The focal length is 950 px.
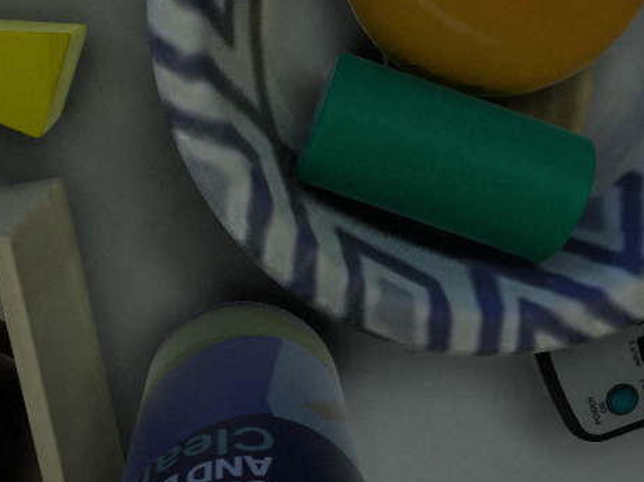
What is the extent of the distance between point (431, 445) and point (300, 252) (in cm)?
8.4

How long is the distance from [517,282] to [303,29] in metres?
0.08

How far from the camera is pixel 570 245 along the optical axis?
22.7cm

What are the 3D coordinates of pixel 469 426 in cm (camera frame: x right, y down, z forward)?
(3.9, 5.0, 25.9)

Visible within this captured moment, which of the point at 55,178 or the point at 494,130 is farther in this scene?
the point at 55,178

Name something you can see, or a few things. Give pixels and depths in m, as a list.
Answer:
- green block [448, 188]: 0.205 m
- yellow block [17, 73]: 0.198 m

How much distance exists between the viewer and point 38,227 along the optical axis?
0.20 m

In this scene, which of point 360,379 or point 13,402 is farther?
point 360,379

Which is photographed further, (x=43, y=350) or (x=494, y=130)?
(x=494, y=130)

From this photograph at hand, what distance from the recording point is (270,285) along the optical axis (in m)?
0.24

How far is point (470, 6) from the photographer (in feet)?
0.67

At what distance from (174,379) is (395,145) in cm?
6.8

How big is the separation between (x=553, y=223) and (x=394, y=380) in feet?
0.23

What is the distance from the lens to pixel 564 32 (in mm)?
207

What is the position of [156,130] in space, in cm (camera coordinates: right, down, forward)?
(-4.1, -2.7, 23.2)

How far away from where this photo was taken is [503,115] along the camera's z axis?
0.21 meters

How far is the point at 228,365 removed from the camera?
0.644 ft

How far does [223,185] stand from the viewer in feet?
0.65
